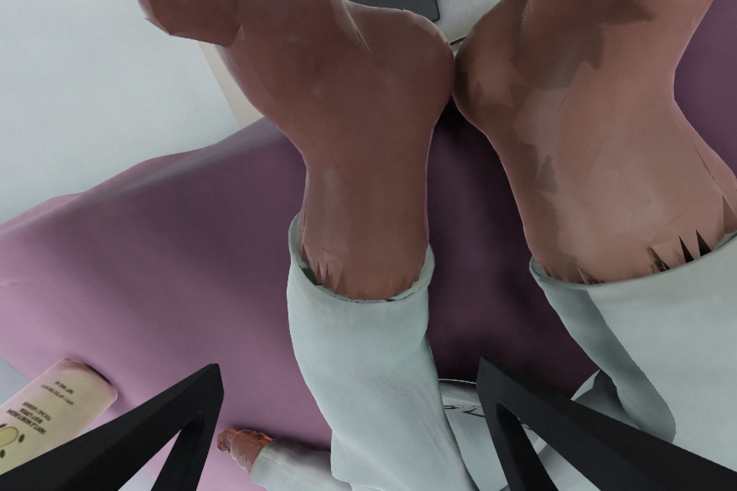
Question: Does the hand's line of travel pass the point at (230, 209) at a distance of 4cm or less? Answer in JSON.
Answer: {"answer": false}

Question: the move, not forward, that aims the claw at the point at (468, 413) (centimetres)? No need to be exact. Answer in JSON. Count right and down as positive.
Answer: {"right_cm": 6, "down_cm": 5}

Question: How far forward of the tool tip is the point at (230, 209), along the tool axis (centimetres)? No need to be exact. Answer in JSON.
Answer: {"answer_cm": 8}

